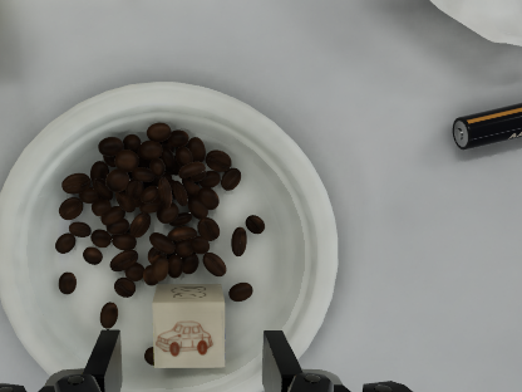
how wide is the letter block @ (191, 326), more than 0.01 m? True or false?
True
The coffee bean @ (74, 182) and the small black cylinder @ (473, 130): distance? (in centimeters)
17.1 cm
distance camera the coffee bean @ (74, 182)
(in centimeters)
22.4 cm
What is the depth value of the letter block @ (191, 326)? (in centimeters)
21.3 cm
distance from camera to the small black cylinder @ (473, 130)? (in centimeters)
21.5 cm
